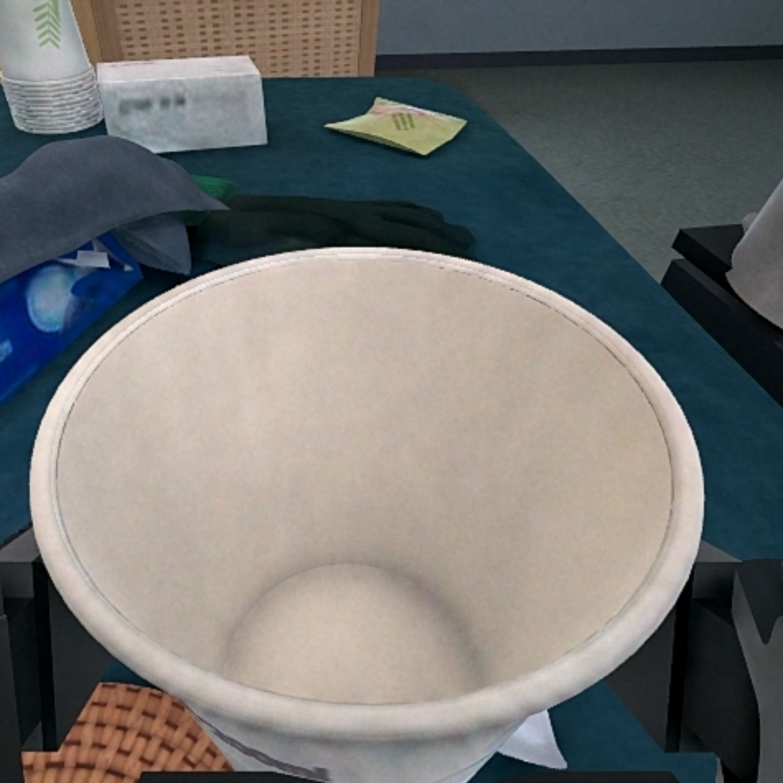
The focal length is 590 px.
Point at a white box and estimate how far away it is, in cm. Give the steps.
Pixel: (188, 106)
Edges: (102, 109), (263, 100)
Span in pixels = √((263 - 102)² + (109 - 100)²) = 161 px
True span ≈ 13.0 cm
Distance from the camera = focal length · true span / span in pixels = 590 · 13.0 / 161 = 47.6 cm
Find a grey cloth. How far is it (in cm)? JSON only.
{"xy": [2, 236], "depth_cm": 25.2}
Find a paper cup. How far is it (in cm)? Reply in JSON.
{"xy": [421, 584], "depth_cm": 13.5}
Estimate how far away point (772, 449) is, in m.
0.26
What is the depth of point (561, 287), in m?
0.36
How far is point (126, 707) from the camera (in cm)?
17.4
